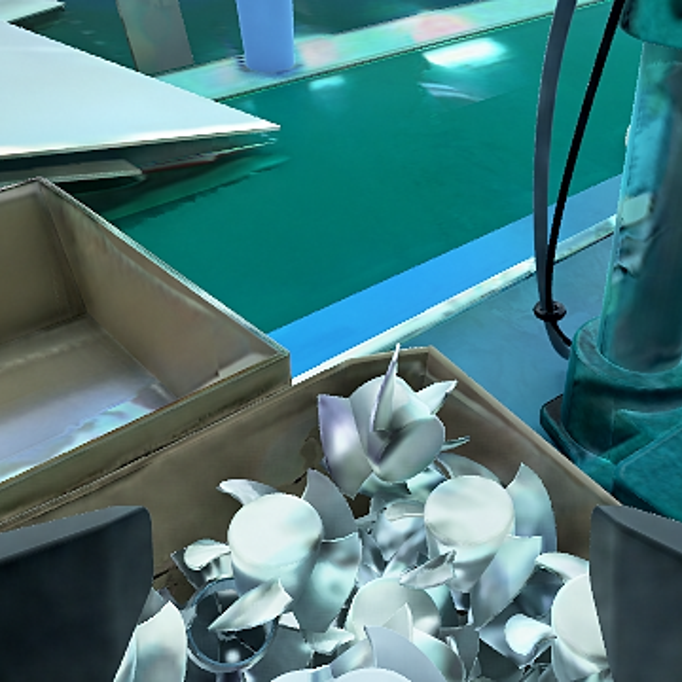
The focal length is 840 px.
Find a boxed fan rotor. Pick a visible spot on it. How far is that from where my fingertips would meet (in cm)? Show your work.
Where the fingertips would meet: pixel (372, 550), depth ≈ 10.8 cm
Boxed fan rotor: pixel (497, 520), depth ≈ 21.6 cm
Ahead = object depth - fingertip depth = 21.6 - 10.8 = 10.8 cm
Right of the fingertips ≈ 2.5 cm
Down from the fingertips ≈ 1.9 cm
Total distance = √(ahead² + right² + down²) = √(10.8² + 2.5² + 1.9²) = 11.2 cm
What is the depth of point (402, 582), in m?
0.218
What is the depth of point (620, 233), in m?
0.293
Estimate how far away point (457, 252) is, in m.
0.476
